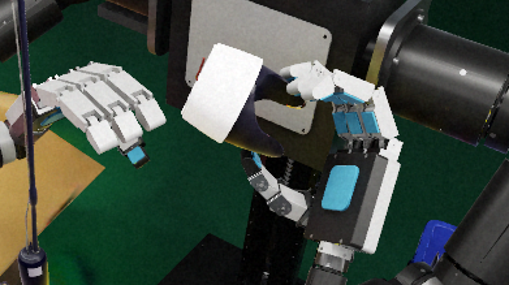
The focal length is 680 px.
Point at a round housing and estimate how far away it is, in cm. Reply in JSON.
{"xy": [242, 73], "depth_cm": 77.2}
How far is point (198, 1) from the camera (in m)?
1.02
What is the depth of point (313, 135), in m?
1.04
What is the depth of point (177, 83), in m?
1.13
